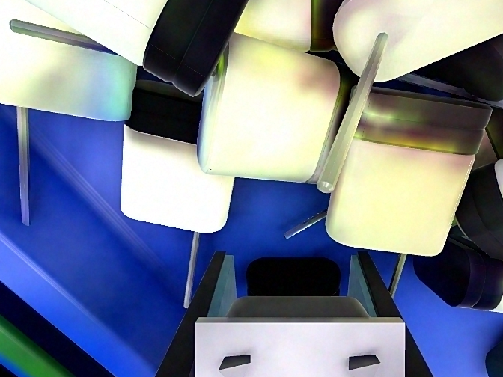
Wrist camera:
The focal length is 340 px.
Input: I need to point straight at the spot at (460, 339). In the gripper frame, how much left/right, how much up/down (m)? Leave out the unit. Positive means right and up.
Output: [0.086, -0.048]
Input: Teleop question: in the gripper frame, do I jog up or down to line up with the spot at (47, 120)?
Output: up
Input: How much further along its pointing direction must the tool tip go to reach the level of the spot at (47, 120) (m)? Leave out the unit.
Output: 0.016
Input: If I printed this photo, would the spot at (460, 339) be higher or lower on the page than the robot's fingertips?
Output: lower
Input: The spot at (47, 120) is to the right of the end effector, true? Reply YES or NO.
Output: NO
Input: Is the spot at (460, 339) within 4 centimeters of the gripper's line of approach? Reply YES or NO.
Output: NO
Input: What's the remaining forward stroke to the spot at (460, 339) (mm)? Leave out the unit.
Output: 16
